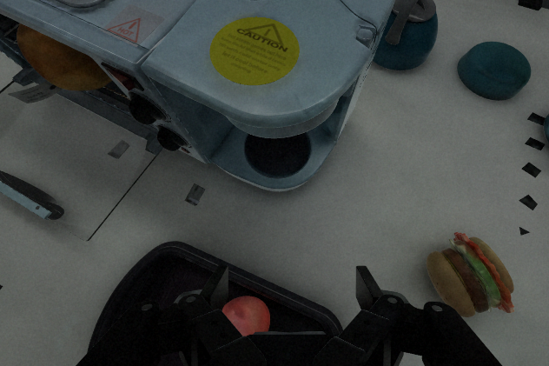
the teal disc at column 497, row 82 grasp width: 10.3 centimeters
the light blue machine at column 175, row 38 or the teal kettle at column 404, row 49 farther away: the teal kettle
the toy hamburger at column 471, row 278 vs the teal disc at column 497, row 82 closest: the toy hamburger
